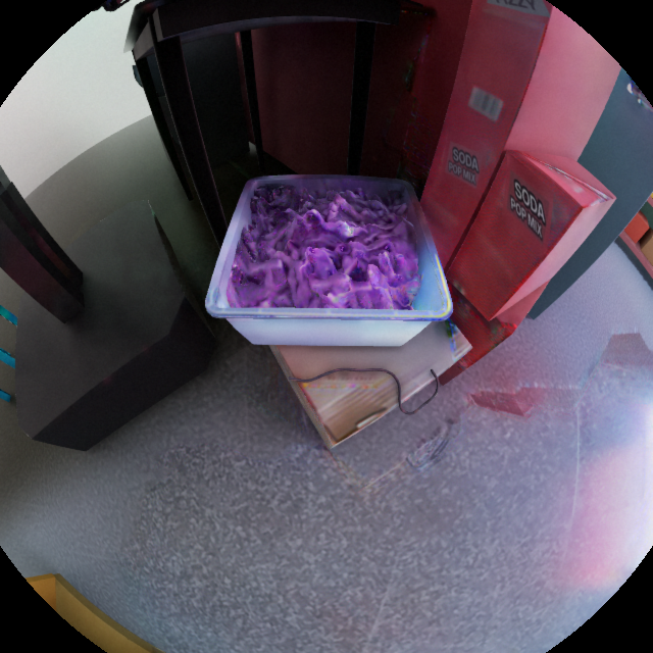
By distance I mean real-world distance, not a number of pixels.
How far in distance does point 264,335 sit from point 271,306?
43 millimetres

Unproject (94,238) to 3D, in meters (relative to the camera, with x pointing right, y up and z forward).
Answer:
(-0.731, 0.278, 0.601)

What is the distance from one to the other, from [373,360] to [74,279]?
2.497 ft

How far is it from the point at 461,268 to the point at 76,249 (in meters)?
1.054

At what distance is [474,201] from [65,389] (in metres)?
0.833

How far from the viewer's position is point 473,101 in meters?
0.210

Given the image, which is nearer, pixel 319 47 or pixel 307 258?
pixel 307 258

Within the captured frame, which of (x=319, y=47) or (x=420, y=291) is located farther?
(x=319, y=47)

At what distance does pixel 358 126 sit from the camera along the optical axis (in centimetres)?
51.9

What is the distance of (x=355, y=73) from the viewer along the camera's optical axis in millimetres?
403

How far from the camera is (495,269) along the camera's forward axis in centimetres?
33.3

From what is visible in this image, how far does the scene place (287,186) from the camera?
432 mm

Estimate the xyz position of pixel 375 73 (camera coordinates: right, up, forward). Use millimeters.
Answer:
(120, 613, 447)

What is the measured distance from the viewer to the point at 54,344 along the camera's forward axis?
43.3 cm

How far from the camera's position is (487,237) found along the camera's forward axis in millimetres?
316

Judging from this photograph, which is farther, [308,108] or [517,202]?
[308,108]

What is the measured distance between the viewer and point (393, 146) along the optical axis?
575mm
